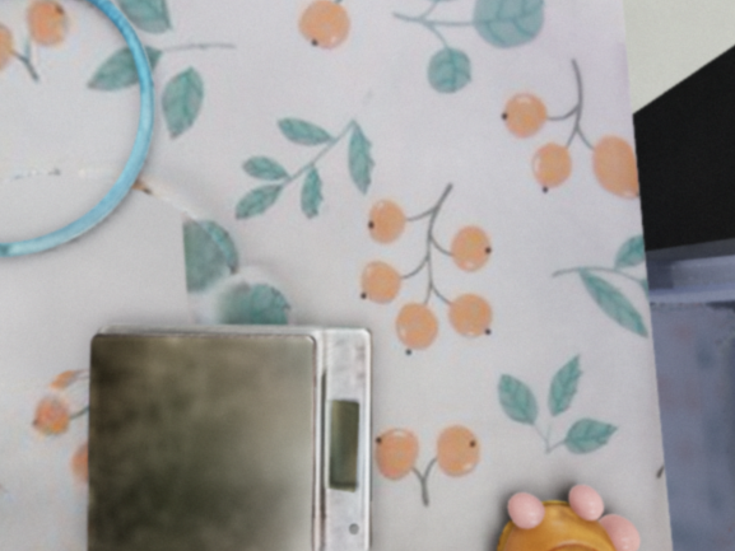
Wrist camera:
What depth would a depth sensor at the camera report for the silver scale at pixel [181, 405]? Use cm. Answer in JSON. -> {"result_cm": 17.5}
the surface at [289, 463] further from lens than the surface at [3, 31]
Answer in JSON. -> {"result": false}
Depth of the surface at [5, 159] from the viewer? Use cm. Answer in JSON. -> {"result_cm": 19.7}
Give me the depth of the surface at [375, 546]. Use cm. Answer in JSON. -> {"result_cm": 18.8}
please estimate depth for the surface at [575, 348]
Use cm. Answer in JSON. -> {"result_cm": 19.1}
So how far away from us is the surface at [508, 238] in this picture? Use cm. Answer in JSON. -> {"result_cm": 19.4}
